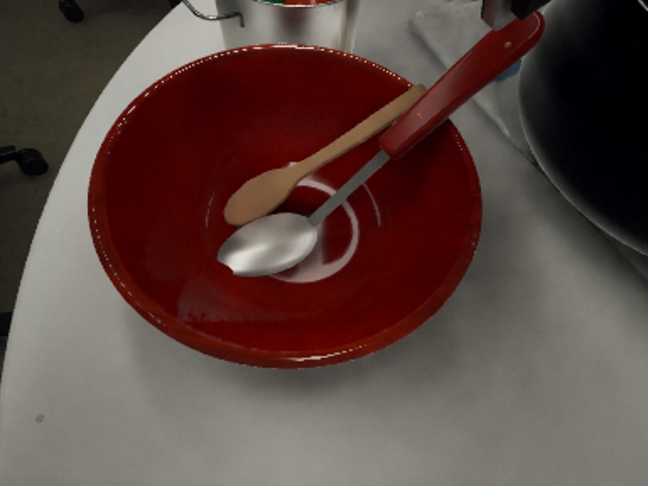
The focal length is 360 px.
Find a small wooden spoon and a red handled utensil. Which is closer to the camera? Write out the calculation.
Small wooden spoon: at (275, 189), depth ≈ 19.0 cm
Red handled utensil: at (451, 90), depth ≈ 16.6 cm
Compare the depths: 16.6 < 19.0
Answer: red handled utensil
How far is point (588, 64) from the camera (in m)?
0.18
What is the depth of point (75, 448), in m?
0.15
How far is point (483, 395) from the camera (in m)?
0.17
